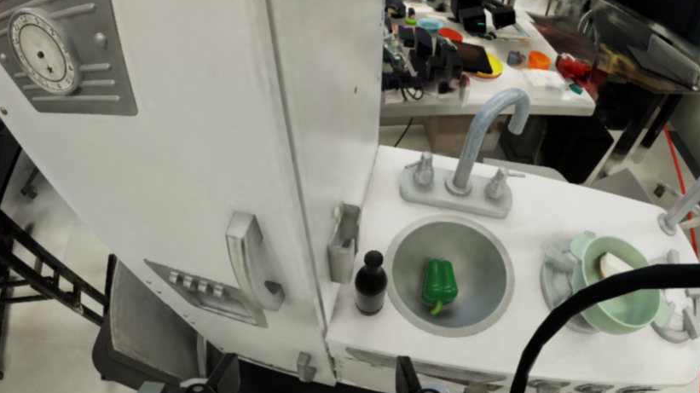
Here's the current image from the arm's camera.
1. Tell me how to nudge the arm so it's aiming right at the spot at (x=477, y=185). Give it in cm.
20.6 cm to the right, then 10.0 cm up.
2. Does the end effector have to travel left to line up with the spot at (x=315, y=357)?
Yes.
3. relative position of the spot at (x=494, y=216) wrt fingertips in gripper coords
Give it in cm.
22.4 cm to the right, then 5.8 cm up, then 26.8 cm forward.
4. Along the approach axis only, how far from the fingertips to the green pepper? Give it in cm.
~24.5 cm.
5. Looking at the gripper, is the dark bottle seen at (x=366, y=292) off to its left or its right?
Right.
6. Is the spot at (x=477, y=185) beyond where the jaws end up after a 62 cm advance along their pointing direction?
No.
